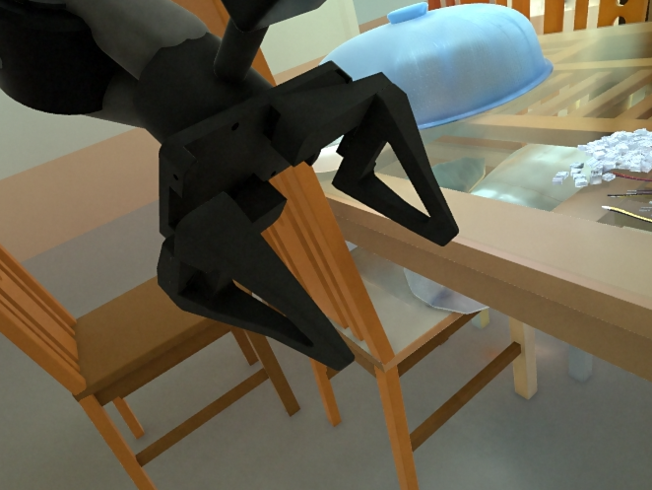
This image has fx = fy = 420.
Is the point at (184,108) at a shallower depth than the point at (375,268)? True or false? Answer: true
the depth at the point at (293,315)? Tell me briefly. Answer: 6.0 in.
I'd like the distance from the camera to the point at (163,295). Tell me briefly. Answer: Its depth is about 45.7 in.
